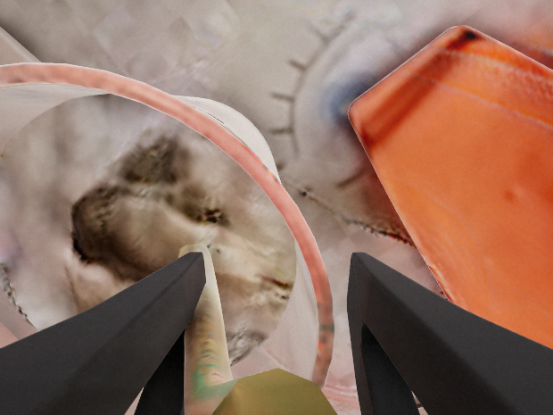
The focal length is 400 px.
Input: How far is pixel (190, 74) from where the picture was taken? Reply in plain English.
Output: Looks like 15.8 centimeters.
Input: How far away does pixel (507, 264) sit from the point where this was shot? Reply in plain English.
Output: Close to 15.8 centimeters.
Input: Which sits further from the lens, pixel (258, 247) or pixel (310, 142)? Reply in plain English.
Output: My answer is pixel (310, 142).
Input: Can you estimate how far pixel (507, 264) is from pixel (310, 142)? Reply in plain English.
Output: I'd say 9.1 centimeters.
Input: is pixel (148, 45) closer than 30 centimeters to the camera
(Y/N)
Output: Y
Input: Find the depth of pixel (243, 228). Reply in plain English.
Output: Estimated at 10.2 centimeters.
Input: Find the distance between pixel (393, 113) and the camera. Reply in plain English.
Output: Roughly 14.3 centimeters.
